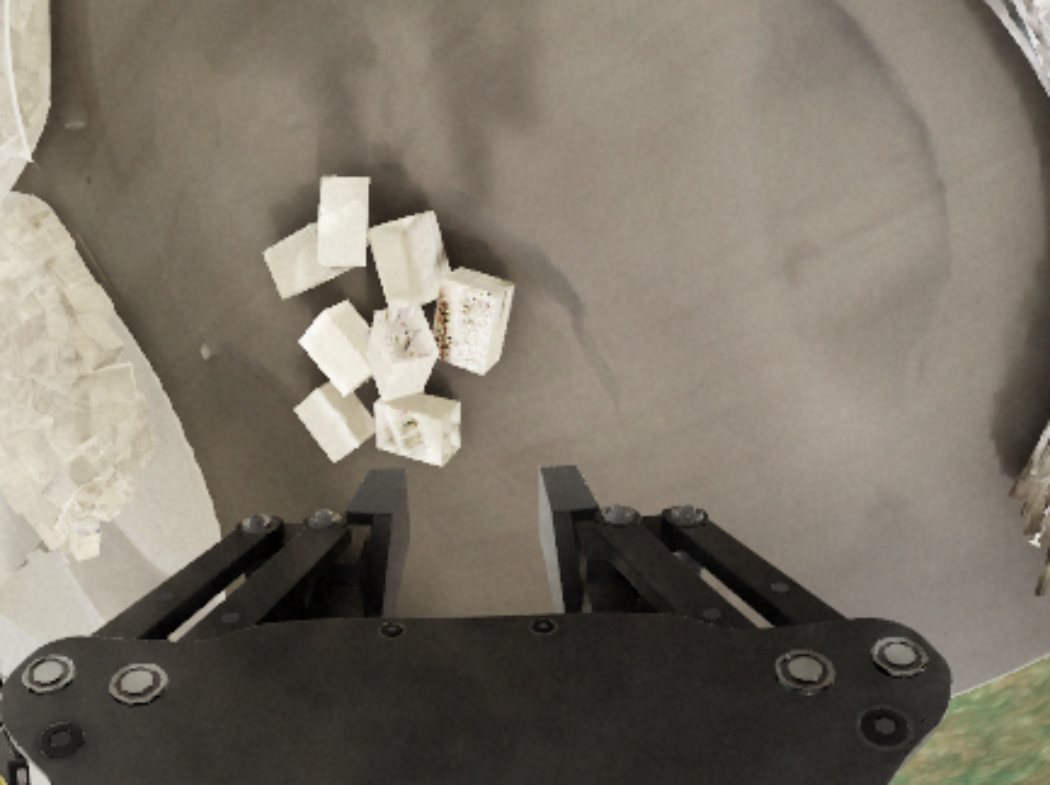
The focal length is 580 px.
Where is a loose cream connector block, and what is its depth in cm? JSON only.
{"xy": [423, 432], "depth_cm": 17.6}
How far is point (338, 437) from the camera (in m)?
0.19
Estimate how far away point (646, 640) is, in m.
0.05
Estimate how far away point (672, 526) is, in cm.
7.5
